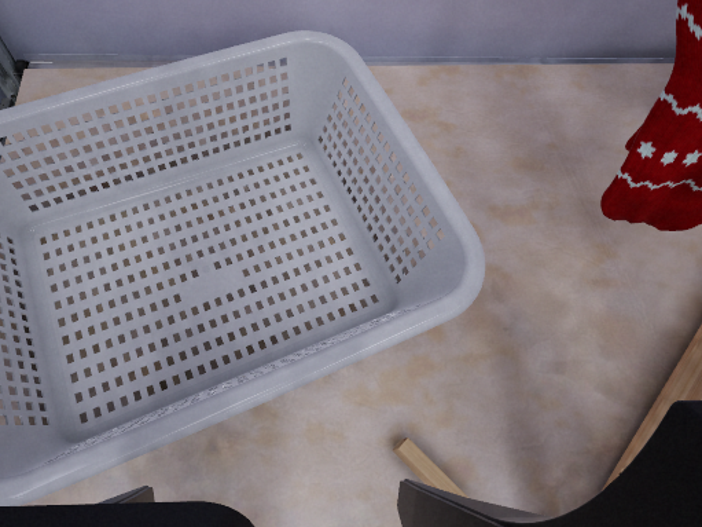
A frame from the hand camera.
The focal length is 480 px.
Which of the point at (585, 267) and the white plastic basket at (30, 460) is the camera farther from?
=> the point at (585, 267)
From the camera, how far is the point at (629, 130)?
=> about 55.2 centimeters
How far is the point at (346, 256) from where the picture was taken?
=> about 43.7 centimeters
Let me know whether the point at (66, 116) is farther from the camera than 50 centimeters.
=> no
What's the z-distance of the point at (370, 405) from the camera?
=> about 39.2 centimeters
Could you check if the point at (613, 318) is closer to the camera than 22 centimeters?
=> no
